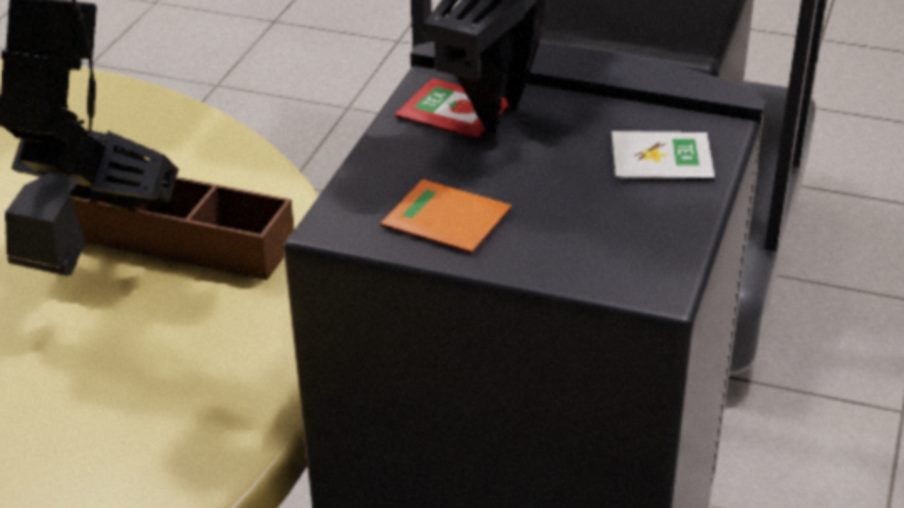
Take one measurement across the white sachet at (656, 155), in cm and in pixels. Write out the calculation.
Physical span: about 7.5 cm
Endpoints: (613, 155), (710, 155)
Apparent span = 710 - 613 = 97 px
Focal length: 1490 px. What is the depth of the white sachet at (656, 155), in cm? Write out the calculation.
Distance = focal length * physical span / apparent span = 1490 * 7.5 / 97 = 115.2 cm
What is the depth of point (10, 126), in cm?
126.4
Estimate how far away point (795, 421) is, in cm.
237.0
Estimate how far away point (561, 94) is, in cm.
122.3
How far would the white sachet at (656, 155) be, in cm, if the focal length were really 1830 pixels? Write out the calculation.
Distance = focal length * physical span / apparent span = 1830 * 7.5 / 97 = 141.5 cm
